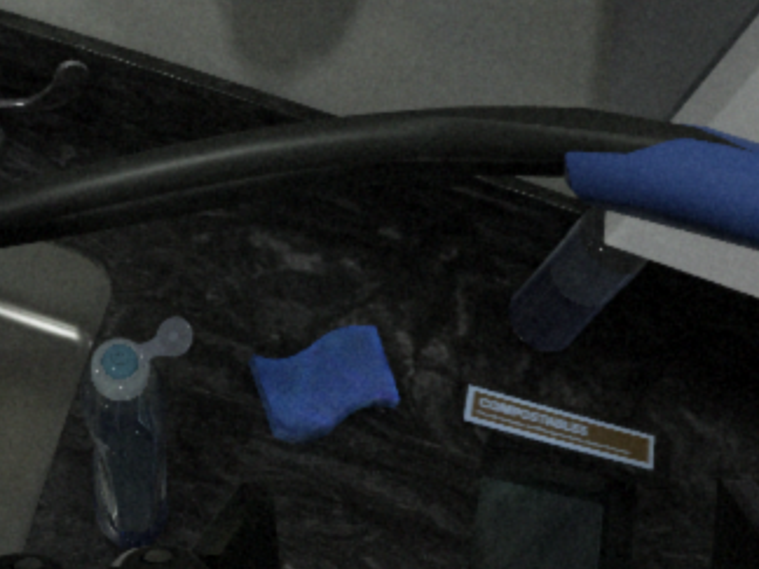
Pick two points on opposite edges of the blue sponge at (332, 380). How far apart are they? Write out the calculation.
Actual size ≈ 10.9 cm
Opposite edges: (262, 404), (388, 362)
Size in pixels = sqrt((388 - 262)^2 + (404 - 362)^2) = 133 px
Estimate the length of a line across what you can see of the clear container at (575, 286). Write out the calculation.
Actual size ≈ 6.2 cm
Opposite edges: (546, 259), (599, 311)
Size in pixels = sqrt((599 - 546)^2 + (311 - 259)^2) = 74 px
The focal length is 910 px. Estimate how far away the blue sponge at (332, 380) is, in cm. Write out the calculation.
Distance from the camera = focal length * actual size / size in pixels = 910 * 10.9 / 133 = 74.6 cm
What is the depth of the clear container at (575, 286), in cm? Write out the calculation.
Distance from the camera = focal length * actual size / size in pixels = 910 * 6.2 / 74 = 76.2 cm
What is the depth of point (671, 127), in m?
0.09
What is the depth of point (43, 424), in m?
0.75
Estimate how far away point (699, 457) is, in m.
0.82
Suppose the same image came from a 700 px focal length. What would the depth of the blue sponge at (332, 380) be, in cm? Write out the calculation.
Distance from the camera = focal length * actual size / size in pixels = 700 * 10.9 / 133 = 57.4 cm
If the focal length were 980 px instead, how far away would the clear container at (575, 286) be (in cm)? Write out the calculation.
Distance from the camera = focal length * actual size / size in pixels = 980 * 6.2 / 74 = 82.1 cm
